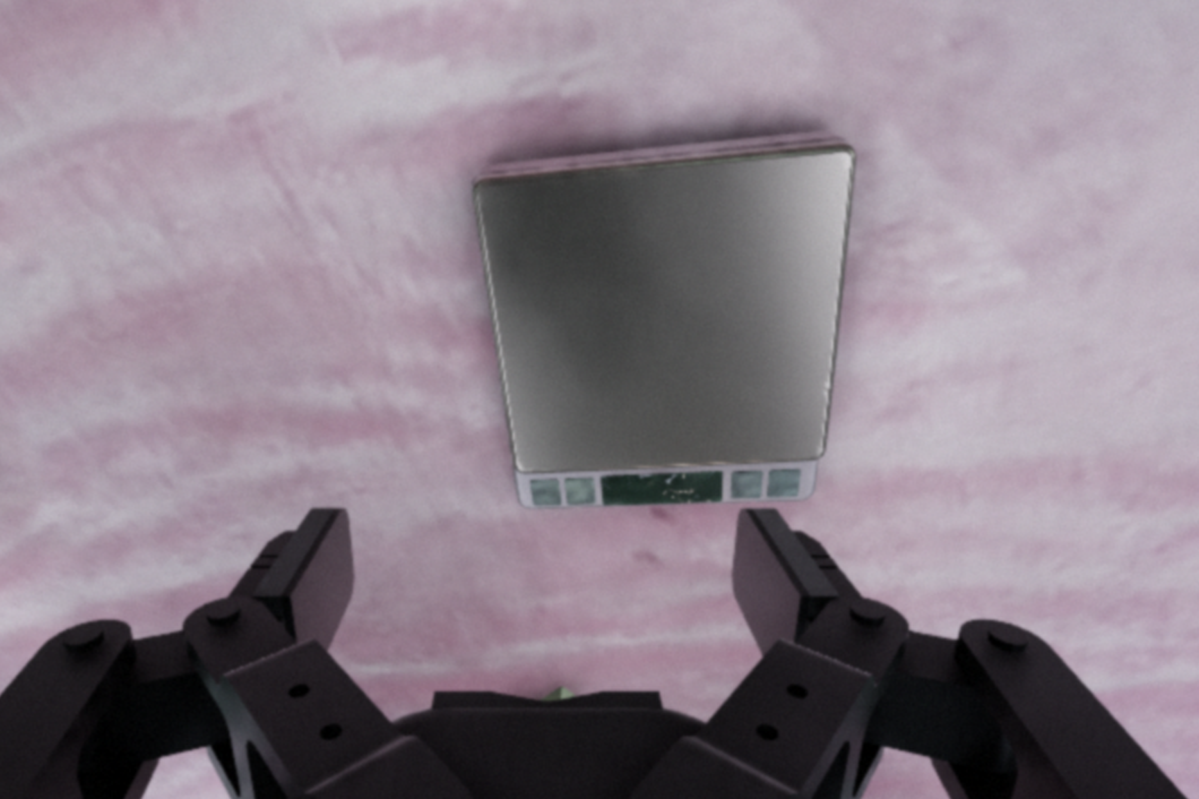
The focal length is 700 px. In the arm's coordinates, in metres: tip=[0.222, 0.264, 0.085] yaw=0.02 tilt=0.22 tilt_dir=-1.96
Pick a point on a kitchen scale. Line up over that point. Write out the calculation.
Kitchen scale: pixel (642, 323)
Where the gripper would land: (559, 398)
Error right in the image ≈ 0.025 m
Error up in the image ≈ 0.026 m
Image right, in the arm's axes = (cos(yaw), sin(yaw)) = (cos(0.02), sin(0.02)) = (1.000, 0.020)
Image up, in the arm's axes = (-sin(yaw), cos(yaw)) = (-0.020, 1.000)
Move = error right · image right + error up · image up = 0.025 · (1.000, 0.020) + 0.026 · (-0.020, 1.000) = (0.024, 0.026) m
Target = tip + move = (0.222, 0.264) + (0.024, 0.026) = (0.246, 0.290) m
Length of the move = √(0.024² + 0.026²) = 0.035 m
Already lined up (within 0.02 m)? 0.035 ≥ 0.02, so no
